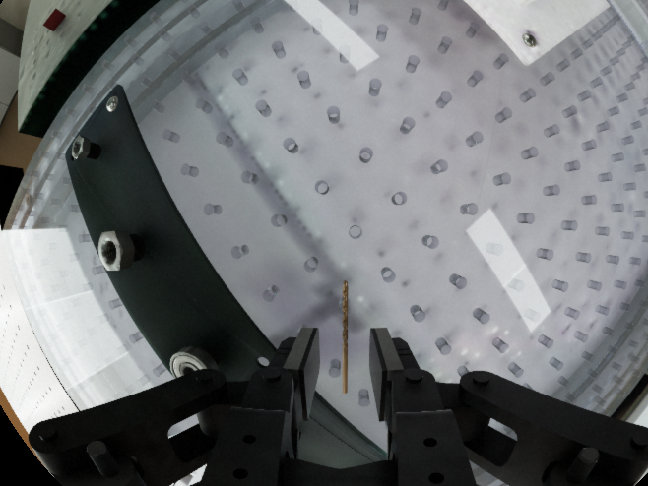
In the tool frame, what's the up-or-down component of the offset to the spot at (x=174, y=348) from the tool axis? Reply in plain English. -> On the wrist cam picture, the spot at (x=174, y=348) is away from where the fingers aim, vertically, by 16 millimetres down.
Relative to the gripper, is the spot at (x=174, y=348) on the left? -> Yes
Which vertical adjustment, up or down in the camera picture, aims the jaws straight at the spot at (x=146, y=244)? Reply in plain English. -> Per the wrist feed, pointing the jaws at the spot at (x=146, y=244) needs a move up.
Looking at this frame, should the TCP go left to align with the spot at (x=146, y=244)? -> Yes
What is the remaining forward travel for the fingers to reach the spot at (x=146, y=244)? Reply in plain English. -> The forward offset of the spot at (x=146, y=244) from the gripper's fingertips along the gripper's axis is 14 millimetres.
